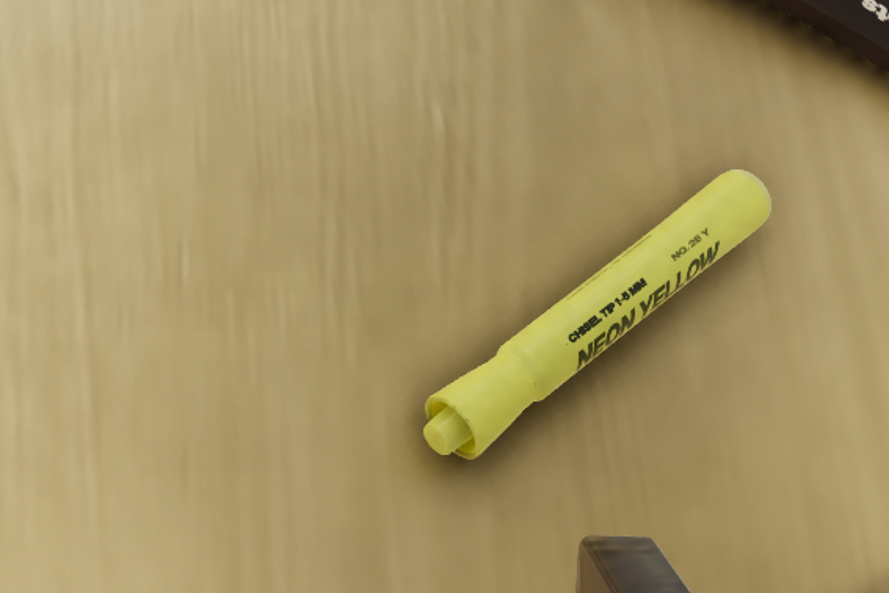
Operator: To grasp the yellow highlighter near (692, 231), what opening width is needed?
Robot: I'd put it at 1.7 cm.
